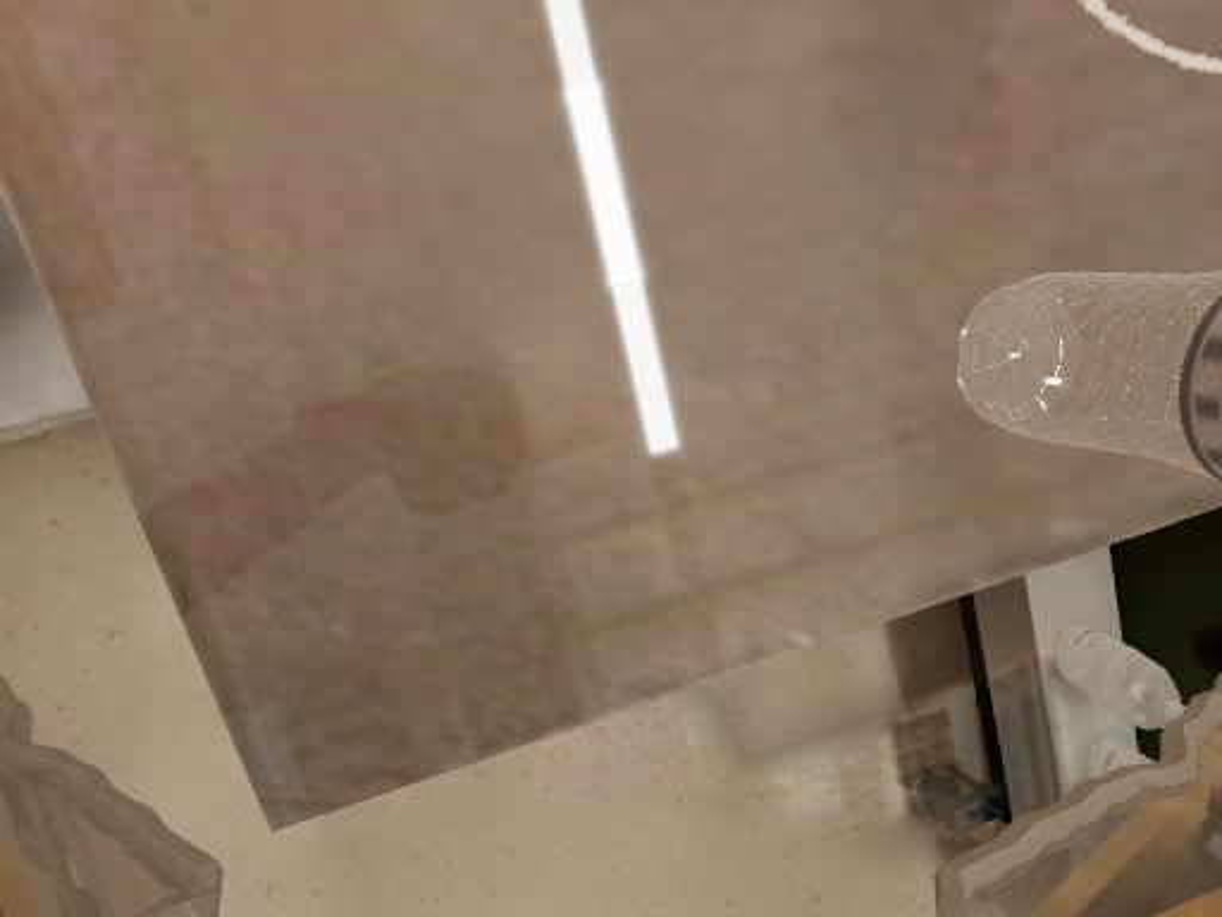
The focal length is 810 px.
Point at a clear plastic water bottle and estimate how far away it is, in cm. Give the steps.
Location: (1046, 330)
Edges: (1089, 272), (1089, 448)
Apparent span = 448 - 272 = 176 px
Physical span ≈ 5.8 cm
Depth = focal length · physical span / apparent span = 810 · 5.8 / 176 = 26.7 cm
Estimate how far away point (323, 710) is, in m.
0.291
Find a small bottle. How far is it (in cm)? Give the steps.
Location: (1120, 665)
Edges: (1101, 704), (1138, 649)
Apparent span = √((1138 - 1101)² + (704 - 649)²) = 66 px
Physical span ≈ 6.8 cm
Depth = focal length · physical span / apparent span = 810 · 6.8 / 66 = 83.5 cm
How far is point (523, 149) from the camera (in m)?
0.268
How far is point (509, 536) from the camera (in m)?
0.292
